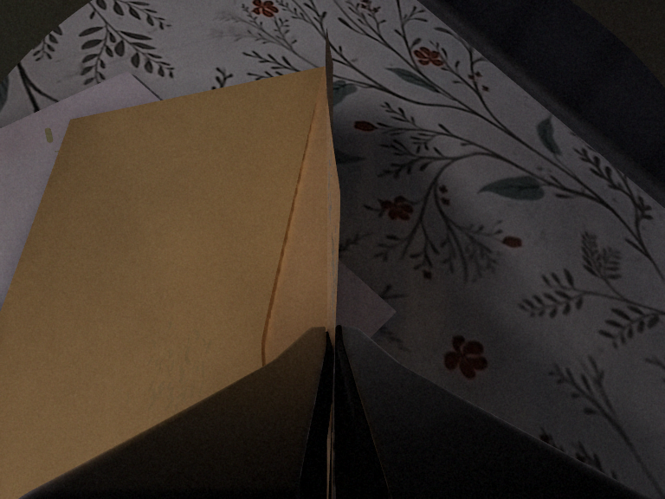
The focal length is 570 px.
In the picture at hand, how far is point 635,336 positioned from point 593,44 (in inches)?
6.69

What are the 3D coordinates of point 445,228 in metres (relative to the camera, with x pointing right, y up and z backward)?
(0.049, 0.009, -0.246)

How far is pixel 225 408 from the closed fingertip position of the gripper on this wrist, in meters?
0.057

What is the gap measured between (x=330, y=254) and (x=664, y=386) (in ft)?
0.582

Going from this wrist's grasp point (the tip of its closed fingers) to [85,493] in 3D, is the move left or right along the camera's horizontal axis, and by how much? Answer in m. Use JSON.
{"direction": "left", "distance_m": 0.018}

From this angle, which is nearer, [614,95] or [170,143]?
[170,143]

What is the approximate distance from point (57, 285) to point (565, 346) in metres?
0.186

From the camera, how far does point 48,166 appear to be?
0.722 feet

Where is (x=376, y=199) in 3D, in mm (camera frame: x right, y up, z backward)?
(19, 22, -247)

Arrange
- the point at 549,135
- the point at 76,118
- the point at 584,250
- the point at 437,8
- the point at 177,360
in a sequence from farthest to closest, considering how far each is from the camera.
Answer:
the point at 437,8 → the point at 549,135 → the point at 584,250 → the point at 76,118 → the point at 177,360

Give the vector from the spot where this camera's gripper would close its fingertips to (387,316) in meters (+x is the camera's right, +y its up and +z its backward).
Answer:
(0.020, -0.003, -0.099)

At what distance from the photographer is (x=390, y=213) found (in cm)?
24.4

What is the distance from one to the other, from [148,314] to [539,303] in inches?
6.05

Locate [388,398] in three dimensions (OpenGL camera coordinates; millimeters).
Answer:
(6, -17, -64)

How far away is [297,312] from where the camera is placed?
15.7cm

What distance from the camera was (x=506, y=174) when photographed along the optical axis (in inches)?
10.67

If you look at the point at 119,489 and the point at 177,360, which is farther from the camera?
the point at 177,360

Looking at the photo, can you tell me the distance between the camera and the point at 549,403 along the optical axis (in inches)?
8.24

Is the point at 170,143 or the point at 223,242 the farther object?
the point at 170,143

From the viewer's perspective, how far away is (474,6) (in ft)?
1.188

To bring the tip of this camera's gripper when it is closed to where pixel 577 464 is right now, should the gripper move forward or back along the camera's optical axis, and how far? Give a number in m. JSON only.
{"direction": "back", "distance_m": 0.068}

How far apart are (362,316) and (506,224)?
8.6 centimetres

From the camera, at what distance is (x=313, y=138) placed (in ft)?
0.632

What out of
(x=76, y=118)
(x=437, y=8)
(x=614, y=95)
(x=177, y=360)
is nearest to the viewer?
(x=177, y=360)

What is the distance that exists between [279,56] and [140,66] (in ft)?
0.220

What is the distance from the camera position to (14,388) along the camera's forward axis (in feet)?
0.542

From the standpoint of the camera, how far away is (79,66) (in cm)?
25.7
